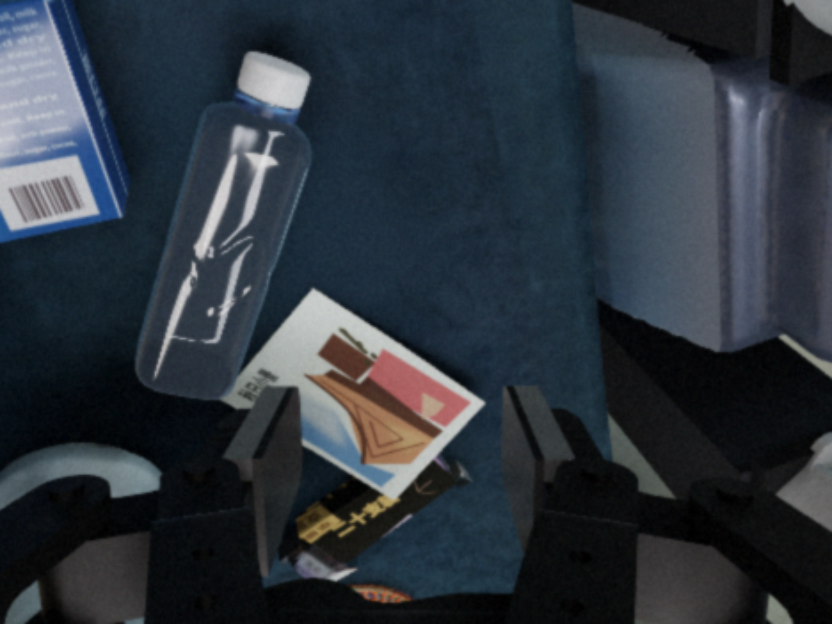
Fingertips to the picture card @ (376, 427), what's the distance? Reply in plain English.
Right now, the picture card is 33.8 centimeters from the gripper tips.

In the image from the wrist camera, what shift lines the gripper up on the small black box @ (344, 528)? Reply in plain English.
You point straight at the small black box @ (344, 528) after moving 4.4 centimeters to the left and 21.7 centimeters down.

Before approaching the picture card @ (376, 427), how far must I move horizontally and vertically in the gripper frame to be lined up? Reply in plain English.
The sideways and vertical offset from the gripper's axis to the picture card @ (376, 427) is 2.1 centimeters to the left and 13.5 centimeters down.

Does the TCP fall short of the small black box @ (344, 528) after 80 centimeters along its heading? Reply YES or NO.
NO

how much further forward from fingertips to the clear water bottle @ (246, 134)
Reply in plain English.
The approach depth from the fingertips to the clear water bottle @ (246, 134) is about 19.6 centimeters.

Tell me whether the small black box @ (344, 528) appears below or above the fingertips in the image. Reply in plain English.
The small black box @ (344, 528) appears below the fingertips in the image.

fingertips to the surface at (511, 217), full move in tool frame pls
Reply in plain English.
Your fingertips get to the surface at (511, 217) if you move the hand 6.3 centimeters to the right, 0.6 centimeters up and 30.7 centimeters forward.

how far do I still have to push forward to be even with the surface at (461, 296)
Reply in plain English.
In the pointing direction, the distance still to close between the jaws and the surface at (461, 296) is 31.4 centimeters.

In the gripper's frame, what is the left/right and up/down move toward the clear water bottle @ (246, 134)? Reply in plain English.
Before approaching the clear water bottle @ (246, 134), the arm must first move 7.4 centimeters to the left and 5.8 centimeters up.

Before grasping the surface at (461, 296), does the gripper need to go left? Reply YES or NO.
NO

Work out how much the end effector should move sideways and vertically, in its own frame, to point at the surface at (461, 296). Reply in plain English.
To center the surface at (461, 296) on the tool axis, the gripper moves 3.4 centimeters to the right and 4.6 centimeters down.

